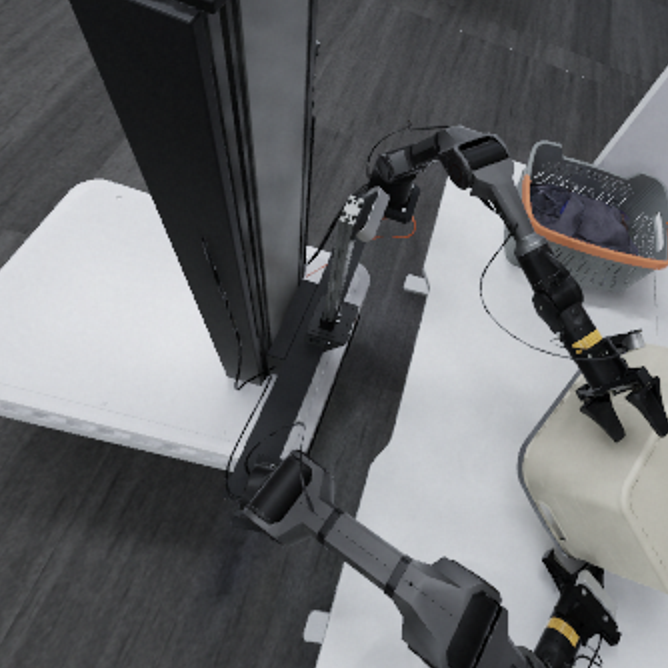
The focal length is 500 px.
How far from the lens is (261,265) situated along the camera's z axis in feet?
2.345

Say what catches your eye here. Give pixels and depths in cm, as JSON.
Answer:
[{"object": "gray basket", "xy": [645, 187], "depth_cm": 102.6}]

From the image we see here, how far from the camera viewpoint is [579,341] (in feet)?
2.252

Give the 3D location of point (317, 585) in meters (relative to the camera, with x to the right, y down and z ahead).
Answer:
(0.017, 0.622, 1.642)

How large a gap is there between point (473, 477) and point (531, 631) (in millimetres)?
245

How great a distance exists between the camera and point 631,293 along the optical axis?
110.7 centimetres

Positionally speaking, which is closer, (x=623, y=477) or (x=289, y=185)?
(x=289, y=185)

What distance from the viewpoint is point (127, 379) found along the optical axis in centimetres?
120.0

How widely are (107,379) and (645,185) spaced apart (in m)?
1.228

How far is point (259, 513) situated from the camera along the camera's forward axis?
788mm

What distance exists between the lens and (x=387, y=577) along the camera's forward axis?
2.225ft

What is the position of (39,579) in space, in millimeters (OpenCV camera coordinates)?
(-612, 508, 1665)

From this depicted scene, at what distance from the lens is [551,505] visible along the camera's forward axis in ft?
2.764

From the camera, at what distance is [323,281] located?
43.37 inches

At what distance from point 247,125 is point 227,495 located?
2.183ft

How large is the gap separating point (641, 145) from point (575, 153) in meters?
1.274
